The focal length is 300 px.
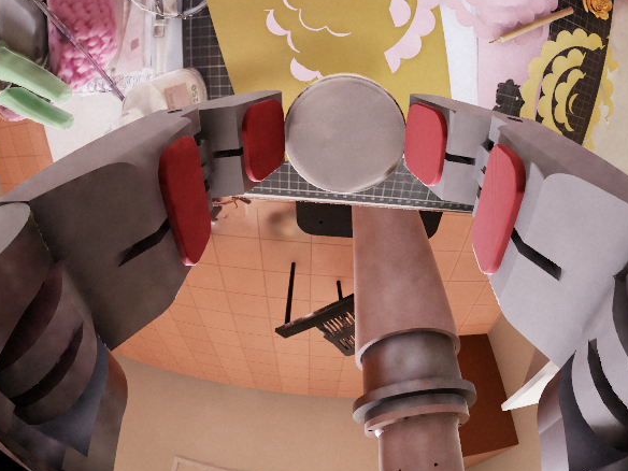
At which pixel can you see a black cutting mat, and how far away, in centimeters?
(593, 25), 16.0 centimeters

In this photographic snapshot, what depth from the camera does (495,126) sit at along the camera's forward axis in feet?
0.25

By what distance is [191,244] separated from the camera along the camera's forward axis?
0.232 feet

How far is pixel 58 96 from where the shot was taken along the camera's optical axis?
0.458ft

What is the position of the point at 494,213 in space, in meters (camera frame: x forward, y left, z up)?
(0.062, -0.042, 0.005)

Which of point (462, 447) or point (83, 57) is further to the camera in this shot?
point (462, 447)

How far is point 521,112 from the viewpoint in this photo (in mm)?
239

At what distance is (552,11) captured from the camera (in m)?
0.17

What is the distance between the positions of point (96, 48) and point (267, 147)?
0.20 meters

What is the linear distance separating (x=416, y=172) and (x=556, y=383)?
0.320 feet

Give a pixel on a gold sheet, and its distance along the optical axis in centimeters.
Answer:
(261, 61), 23.9 centimeters

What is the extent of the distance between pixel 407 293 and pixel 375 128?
12.86 inches

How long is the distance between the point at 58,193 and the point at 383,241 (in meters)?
0.50

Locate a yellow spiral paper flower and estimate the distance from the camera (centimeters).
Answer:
(565, 40), 18.1 centimeters

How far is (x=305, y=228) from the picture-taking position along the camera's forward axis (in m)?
1.02

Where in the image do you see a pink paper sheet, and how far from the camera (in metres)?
(489, 61), 0.215 metres

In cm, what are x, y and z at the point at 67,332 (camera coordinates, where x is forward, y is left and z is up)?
(3.3, 3.6, -1.5)

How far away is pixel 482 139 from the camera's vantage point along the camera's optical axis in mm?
88

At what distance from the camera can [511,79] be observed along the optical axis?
0.22 metres

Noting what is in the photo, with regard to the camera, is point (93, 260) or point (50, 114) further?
point (50, 114)
